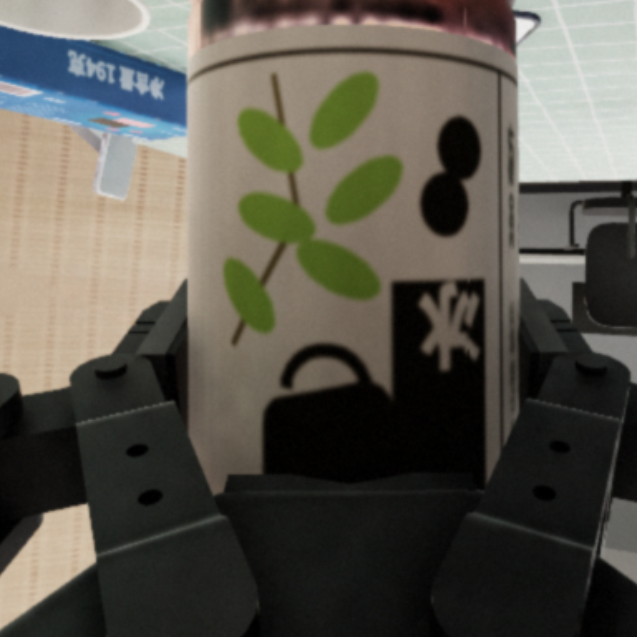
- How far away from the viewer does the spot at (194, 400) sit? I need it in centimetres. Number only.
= 12.3
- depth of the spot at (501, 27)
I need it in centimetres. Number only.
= 11.1
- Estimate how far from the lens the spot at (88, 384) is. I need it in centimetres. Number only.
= 10.9
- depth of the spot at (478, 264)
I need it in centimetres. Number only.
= 11.0
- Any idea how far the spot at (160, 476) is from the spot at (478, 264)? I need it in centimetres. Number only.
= 5.8
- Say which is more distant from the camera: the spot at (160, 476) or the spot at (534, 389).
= spot at (534, 389)
